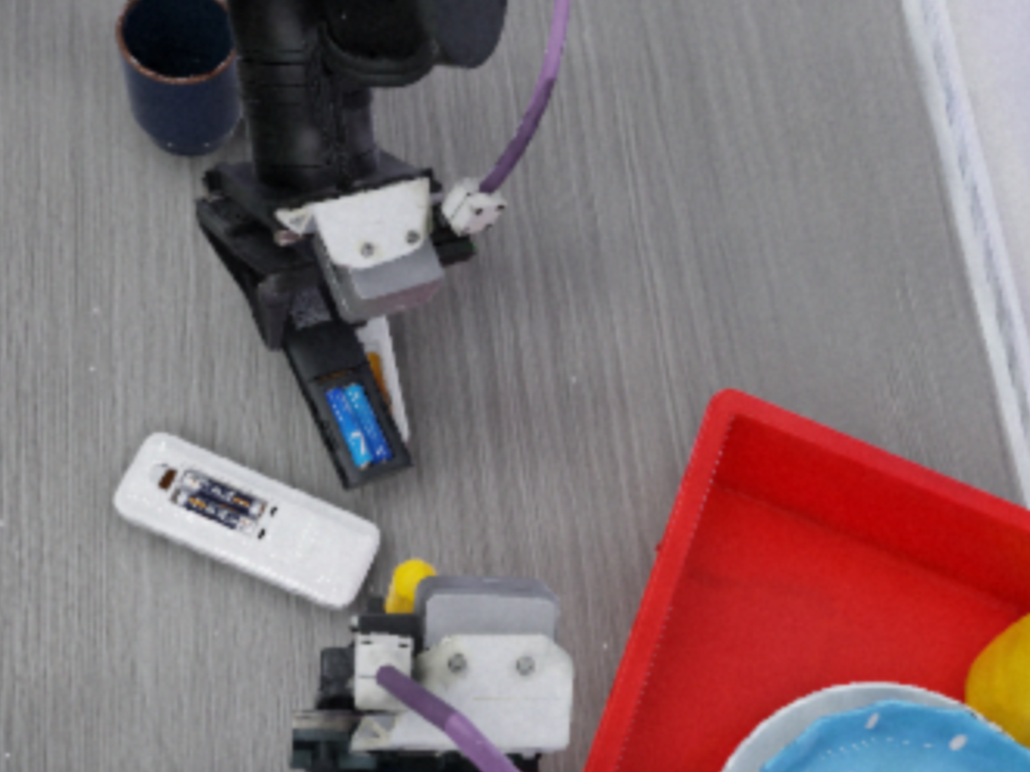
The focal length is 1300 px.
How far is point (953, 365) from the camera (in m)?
0.80
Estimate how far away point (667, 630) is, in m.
0.70
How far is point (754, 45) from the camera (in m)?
0.86
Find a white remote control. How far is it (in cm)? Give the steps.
Pixel: (318, 543)
Edge pixels: (128, 468), (366, 572)
Span in the image = √((366 - 128)² + (572 - 468)²) = 260 px
True span ≈ 13.2 cm
Distance = focal length × true span / span in the image = 1300 × 13.2 / 260 = 66.0 cm
